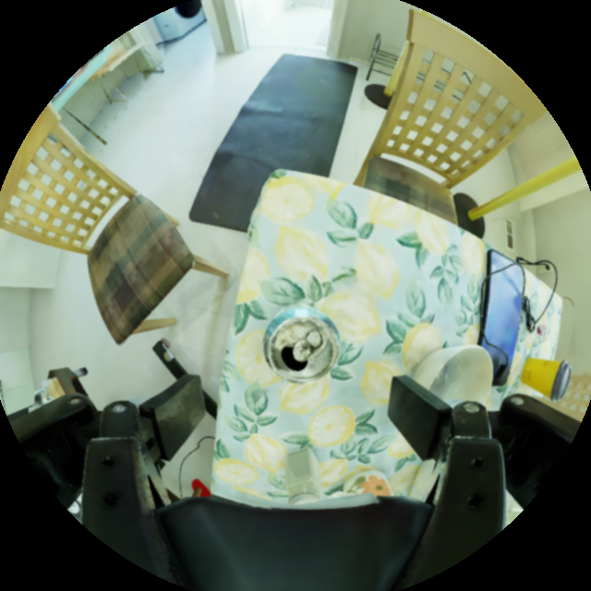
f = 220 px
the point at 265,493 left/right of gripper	left
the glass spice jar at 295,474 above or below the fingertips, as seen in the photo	below
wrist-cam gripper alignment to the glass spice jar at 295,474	0.1 centimetres right, then 19.4 centimetres down
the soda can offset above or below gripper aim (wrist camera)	0.4 centimetres up
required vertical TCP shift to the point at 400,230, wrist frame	14.2 centimetres up
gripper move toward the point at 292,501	0.4 centimetres left, then 19.9 centimetres down, then 7.6 centimetres forward
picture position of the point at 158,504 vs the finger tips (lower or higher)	lower
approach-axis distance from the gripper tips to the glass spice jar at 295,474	12.4 centimetres
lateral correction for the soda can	0.9 centimetres right
